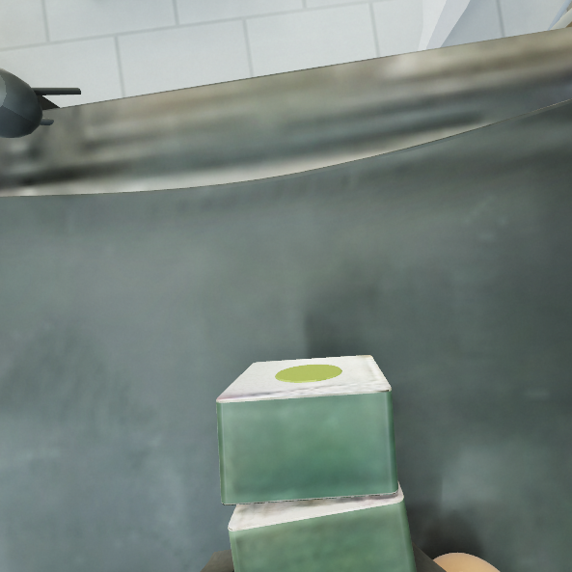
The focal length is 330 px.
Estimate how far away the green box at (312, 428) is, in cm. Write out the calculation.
Real size: about 3.6 cm
Edge pixels: (218, 435), (394, 423)
Size in the image = sqrt((394 - 218)^2 + (435 - 423)^2) = 176 px
Distance from the camera = focal length * real size / size in the image = 330 * 3.6 / 176 = 6.8 cm
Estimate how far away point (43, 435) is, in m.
0.13
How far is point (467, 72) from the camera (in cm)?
13.5
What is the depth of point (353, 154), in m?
0.13
